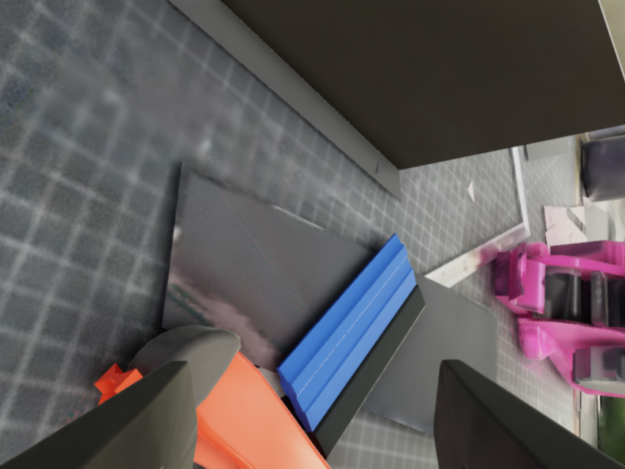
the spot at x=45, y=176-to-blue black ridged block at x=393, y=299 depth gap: 10.3 cm
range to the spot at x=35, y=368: 12.5 cm
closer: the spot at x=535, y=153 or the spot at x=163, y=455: the spot at x=163, y=455
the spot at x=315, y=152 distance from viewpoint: 21.6 cm
